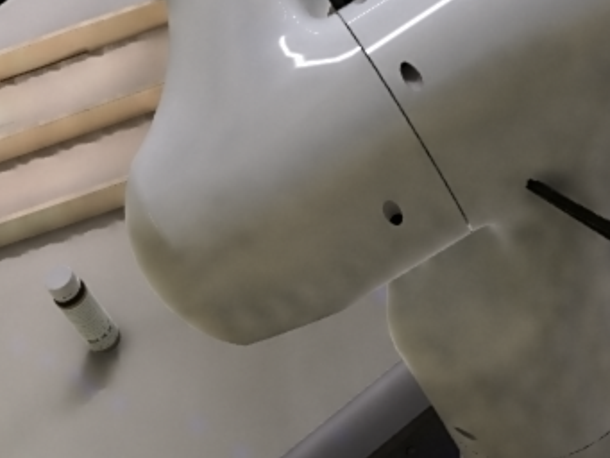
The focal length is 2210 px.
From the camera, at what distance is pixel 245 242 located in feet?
2.94

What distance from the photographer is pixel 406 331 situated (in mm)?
1019

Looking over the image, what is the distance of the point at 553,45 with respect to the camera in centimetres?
88.9

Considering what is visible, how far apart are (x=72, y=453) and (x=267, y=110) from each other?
2.098 feet

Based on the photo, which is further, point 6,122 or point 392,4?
point 6,122

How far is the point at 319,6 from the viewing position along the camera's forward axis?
990mm

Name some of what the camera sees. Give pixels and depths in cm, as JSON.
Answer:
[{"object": "beige tray", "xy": [99, 90], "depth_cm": 170.1}]

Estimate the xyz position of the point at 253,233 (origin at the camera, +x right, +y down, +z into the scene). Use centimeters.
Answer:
(-2.1, 0.2, 89.5)

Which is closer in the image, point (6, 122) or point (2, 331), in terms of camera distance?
point (2, 331)

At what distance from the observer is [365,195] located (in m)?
0.89

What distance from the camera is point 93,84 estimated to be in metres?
1.71

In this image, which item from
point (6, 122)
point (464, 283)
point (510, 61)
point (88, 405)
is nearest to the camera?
point (510, 61)

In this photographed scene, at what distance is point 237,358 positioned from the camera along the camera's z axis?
58.57 inches

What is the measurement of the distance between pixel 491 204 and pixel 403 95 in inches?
2.50

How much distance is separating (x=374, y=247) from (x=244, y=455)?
552 millimetres

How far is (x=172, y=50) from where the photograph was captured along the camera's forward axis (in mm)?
950

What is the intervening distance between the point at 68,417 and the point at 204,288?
2.062ft

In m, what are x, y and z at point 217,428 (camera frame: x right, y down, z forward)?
(-0.058, 0.131, 1.458)
